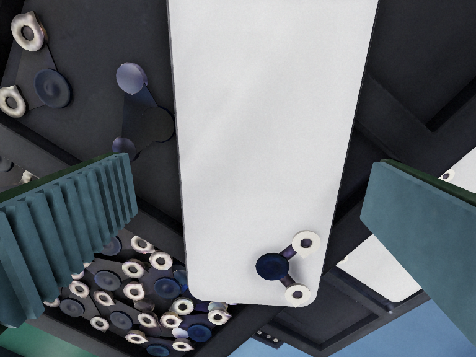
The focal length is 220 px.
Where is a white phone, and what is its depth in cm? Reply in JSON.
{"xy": [244, 235], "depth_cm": 10.9}
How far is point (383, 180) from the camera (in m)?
0.068
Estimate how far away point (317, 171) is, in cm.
9.6
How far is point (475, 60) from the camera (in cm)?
9.2
